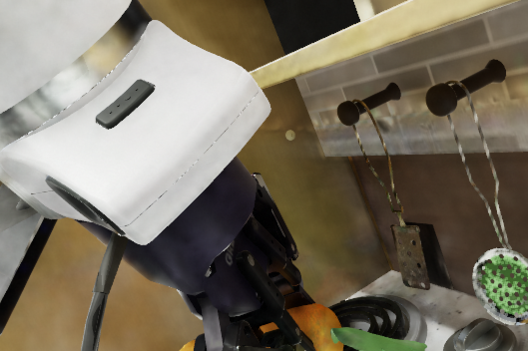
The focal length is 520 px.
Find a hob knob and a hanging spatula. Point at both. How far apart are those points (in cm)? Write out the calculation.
Hob knob: at (477, 342), depth ≈ 37.4 cm
Hanging spatula: at (416, 256), depth ≈ 38.6 cm
Offset in the image plane ≈ 7.3 cm
Depth offset = 38.6 − 37.4 = 1.2 cm
Straight-line distance = √(offset in the image plane² + depth offset²) = √(7.3² + 1.2²) = 7.4 cm
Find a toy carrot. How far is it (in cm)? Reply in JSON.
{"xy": [329, 339], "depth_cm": 31.3}
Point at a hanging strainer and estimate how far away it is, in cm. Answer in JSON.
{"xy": [477, 275], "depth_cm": 32.3}
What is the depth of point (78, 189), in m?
0.152
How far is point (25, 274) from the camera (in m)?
0.235
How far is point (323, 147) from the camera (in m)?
0.511
